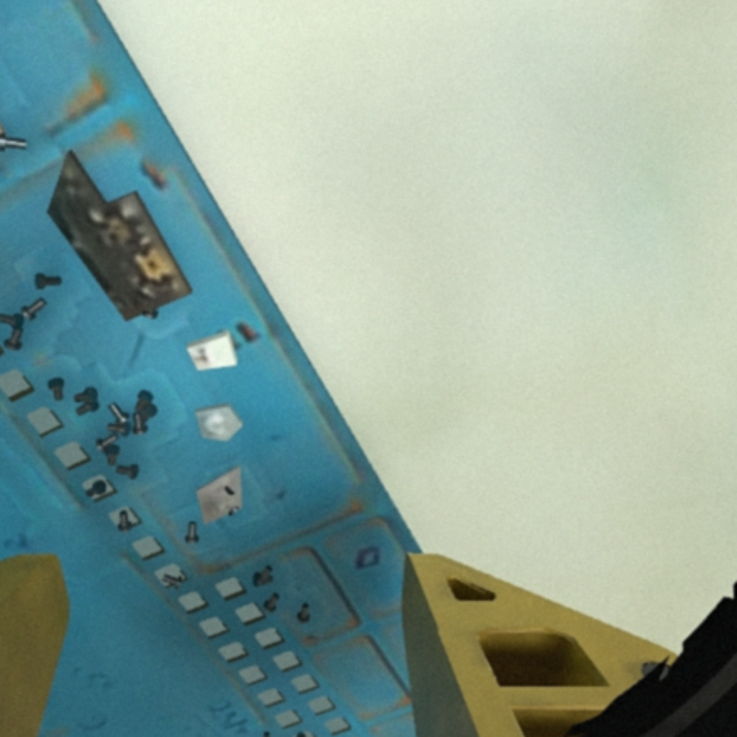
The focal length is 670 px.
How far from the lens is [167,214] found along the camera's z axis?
0.337 feet

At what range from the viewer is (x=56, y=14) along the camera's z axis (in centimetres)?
8.7

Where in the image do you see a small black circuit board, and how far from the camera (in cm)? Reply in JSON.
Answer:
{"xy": [140, 273], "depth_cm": 10.5}

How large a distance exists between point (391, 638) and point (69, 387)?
89mm

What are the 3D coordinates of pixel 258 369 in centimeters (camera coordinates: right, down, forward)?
(-2.0, 0.0, 11.8)

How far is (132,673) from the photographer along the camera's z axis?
154 mm

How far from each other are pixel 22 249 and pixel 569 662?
97 millimetres

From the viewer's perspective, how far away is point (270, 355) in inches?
4.60

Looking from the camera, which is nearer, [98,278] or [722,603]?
[722,603]

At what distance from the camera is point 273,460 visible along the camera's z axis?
12.8cm

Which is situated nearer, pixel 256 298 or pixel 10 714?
pixel 10 714

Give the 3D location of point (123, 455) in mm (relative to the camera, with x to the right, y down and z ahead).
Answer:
(-46, 16, 125)

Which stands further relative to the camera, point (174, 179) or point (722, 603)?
point (174, 179)

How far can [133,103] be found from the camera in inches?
3.69

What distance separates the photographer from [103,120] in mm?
95

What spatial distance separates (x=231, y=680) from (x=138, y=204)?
4.41 inches

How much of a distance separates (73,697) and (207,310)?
4.11 inches

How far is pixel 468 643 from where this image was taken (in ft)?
0.258
